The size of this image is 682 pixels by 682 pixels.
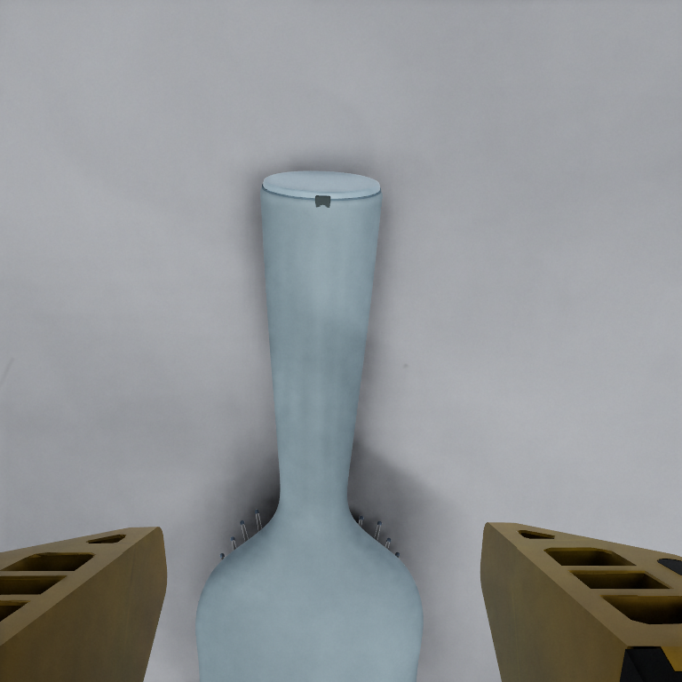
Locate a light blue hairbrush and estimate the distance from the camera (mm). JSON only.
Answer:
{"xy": [269, 594], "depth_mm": 205}

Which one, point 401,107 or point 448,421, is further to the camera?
point 448,421

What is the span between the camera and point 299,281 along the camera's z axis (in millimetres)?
169

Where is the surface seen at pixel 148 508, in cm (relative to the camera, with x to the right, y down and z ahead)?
(-6.6, 5.8, 23.9)

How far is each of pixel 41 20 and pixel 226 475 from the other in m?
0.142

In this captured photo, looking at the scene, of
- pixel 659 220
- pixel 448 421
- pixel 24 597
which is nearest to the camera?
pixel 24 597

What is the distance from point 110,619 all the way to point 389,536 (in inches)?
5.80

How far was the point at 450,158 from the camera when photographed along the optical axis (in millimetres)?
185

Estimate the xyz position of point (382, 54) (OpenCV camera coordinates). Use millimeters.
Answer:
(10, -71, 173)

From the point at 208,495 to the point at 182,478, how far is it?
0.011 metres

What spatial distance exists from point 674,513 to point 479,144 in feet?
0.481

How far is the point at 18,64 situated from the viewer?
17.5 cm

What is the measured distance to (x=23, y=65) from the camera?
17.5 cm

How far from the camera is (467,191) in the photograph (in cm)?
18.9

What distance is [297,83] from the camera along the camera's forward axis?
17.6 cm

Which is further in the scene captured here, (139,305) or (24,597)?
(139,305)

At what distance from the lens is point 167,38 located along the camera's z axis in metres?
0.172

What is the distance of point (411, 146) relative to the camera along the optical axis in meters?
0.183
